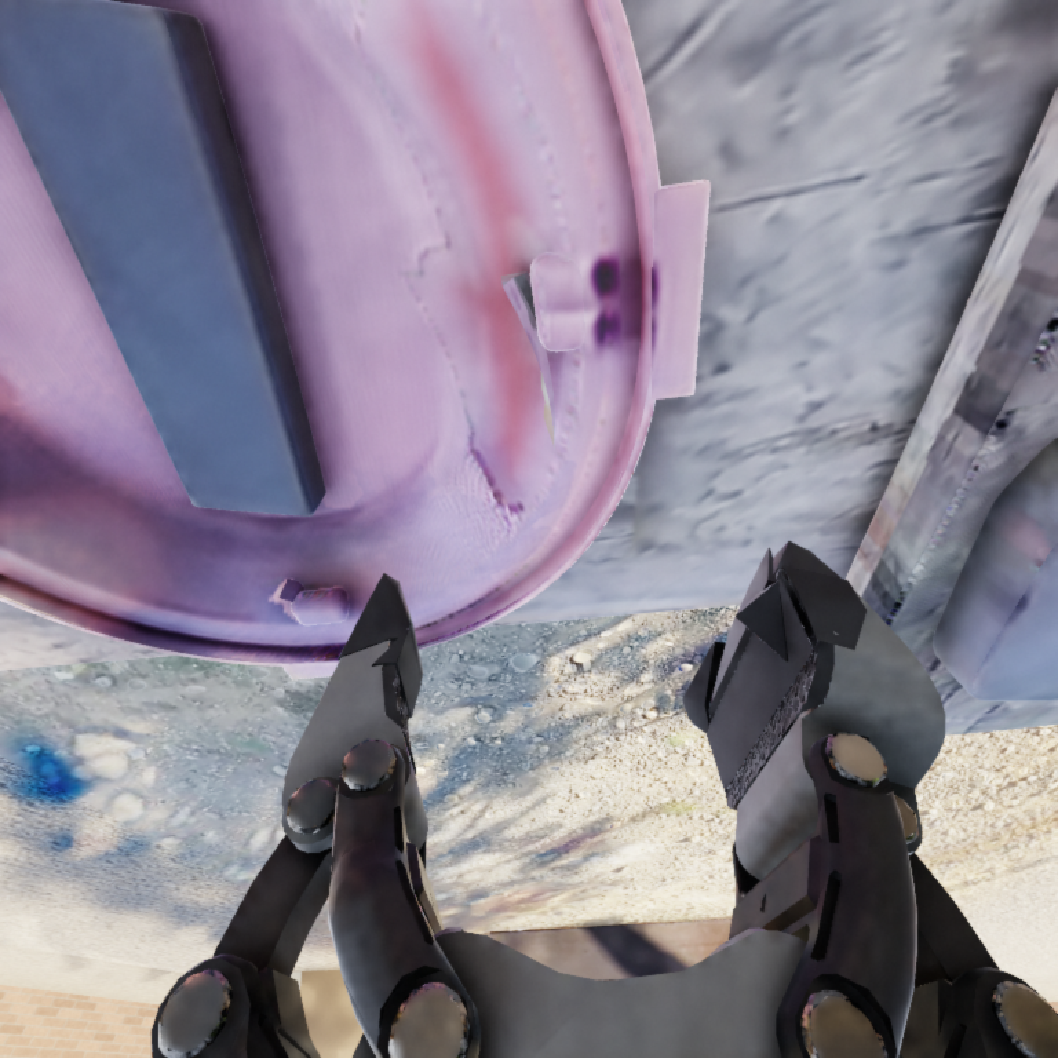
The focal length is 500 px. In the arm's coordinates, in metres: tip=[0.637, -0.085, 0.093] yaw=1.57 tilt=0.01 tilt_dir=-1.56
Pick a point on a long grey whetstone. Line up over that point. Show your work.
Long grey whetstone: pixel (152, 194)
Where the gripper would land: (554, 461)
Gap right in the image ≈ -0.112 m
Gap up in the image ≈ 0.077 m
Image right, in the arm's axes = (cos(yaw), sin(yaw)) = (cos(1.57), sin(1.57)) = (0.001, 1.000)
Image up, in the arm's axes = (-sin(yaw), cos(yaw)) = (-1.000, 0.001)
Move = gap right × image right + gap up × image up = -0.112 × (0.001, 1.000) + 0.077 × (-1.000, 0.001) = (-0.077, -0.112) m
Target = tip + move = (0.637, -0.085) + (-0.077, -0.112) = (0.560, -0.197) m
Distance to move = √((-0.077)² + (-0.112)²) = 0.136 m
Lined up before the move (within 0.02 m)? 0.136 ≥ 0.02, so no
